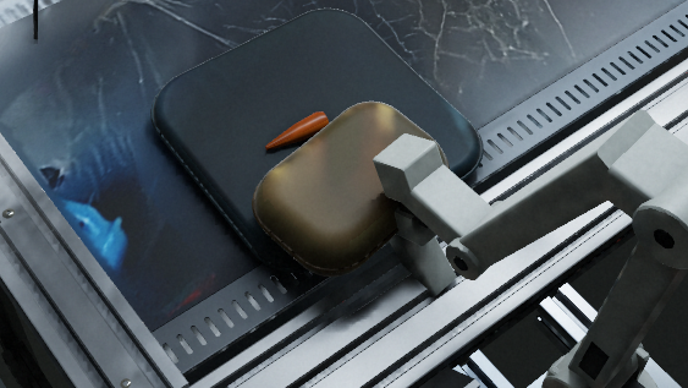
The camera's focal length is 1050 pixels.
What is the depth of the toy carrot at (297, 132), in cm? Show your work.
True size ~ 5.1 cm
Opposite edges: (266, 150), (326, 117)
Size in pixels = sqrt((326 - 266)**2 + (150 - 117)**2) = 68 px
Depth = focal length * true size / size in pixels = 1050 * 5.1 / 68 = 78.8 cm
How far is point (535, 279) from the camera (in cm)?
76.5
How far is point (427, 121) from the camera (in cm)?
82.7
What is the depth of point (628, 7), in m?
0.96
